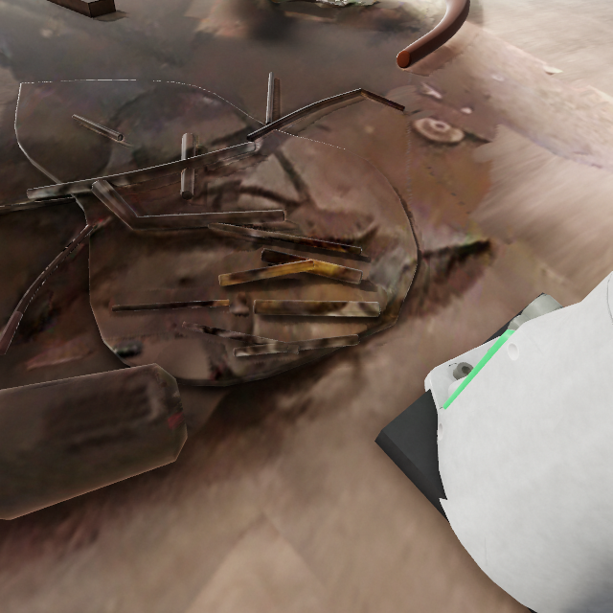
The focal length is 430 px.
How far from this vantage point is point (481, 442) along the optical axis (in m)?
0.223

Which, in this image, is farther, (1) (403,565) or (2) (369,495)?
(2) (369,495)

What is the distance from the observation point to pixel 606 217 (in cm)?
48.2

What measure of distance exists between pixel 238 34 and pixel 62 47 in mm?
264

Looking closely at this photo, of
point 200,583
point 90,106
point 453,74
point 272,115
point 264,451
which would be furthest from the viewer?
point 453,74

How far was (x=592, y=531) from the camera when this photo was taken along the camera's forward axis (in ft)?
0.574

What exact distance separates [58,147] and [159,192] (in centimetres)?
12.0

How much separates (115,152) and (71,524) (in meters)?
0.340

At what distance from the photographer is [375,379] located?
0.305 metres

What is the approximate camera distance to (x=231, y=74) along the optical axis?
59.6cm

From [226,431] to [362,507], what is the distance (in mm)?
93

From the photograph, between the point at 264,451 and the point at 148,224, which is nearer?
the point at 264,451

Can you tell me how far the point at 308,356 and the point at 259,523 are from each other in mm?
110

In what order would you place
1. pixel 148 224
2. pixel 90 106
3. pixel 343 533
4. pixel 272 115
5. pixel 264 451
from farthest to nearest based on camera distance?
pixel 272 115, pixel 90 106, pixel 148 224, pixel 264 451, pixel 343 533

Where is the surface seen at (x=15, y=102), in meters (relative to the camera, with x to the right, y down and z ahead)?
(-0.327, -0.230, 0.479)

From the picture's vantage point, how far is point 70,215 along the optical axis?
0.374m

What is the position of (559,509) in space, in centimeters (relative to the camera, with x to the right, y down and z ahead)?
(10.8, 8.7, 18.3)

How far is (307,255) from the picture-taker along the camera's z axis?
1.196 ft

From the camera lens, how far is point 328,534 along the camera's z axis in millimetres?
237

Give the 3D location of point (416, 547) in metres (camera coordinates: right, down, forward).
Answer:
(0.061, 0.135, 0.238)

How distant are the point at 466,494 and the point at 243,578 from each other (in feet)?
0.409

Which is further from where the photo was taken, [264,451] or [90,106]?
[90,106]

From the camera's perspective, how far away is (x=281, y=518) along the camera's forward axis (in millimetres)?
239
